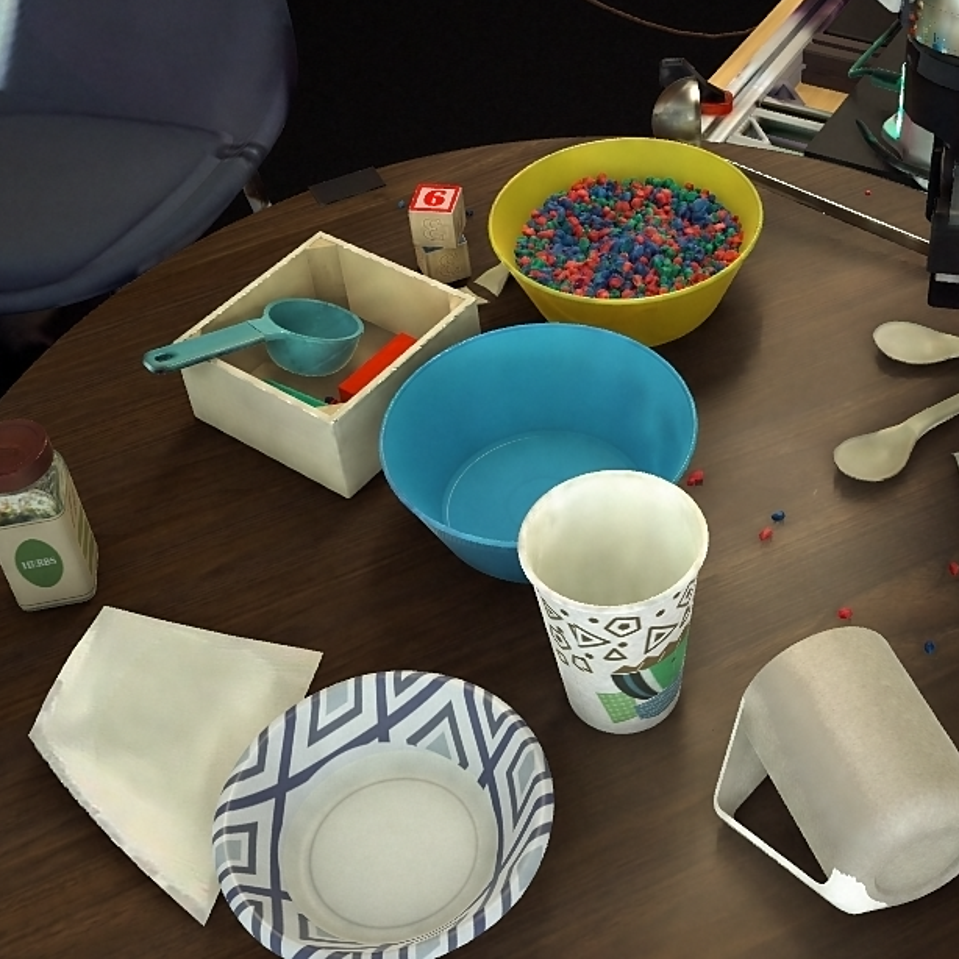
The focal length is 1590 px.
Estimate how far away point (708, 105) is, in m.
1.433
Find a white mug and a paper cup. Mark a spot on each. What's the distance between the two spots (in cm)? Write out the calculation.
White mug: at (847, 684), depth ≈ 71.5 cm
Paper cup: at (628, 627), depth ≈ 72.7 cm
Difference across the image ≈ 10.1 cm
Depth difference = 72.7 − 71.5 = 1.2 cm
Distance = √(difference across the image² + depth difference²) = √(10.1² + 1.2²) = 10.2 cm
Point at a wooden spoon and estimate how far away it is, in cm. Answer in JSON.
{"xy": [905, 342], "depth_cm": 100.0}
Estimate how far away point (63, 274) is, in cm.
213.4
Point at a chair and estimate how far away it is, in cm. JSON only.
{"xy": [38, 124], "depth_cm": 238.4}
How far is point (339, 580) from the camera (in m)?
0.888
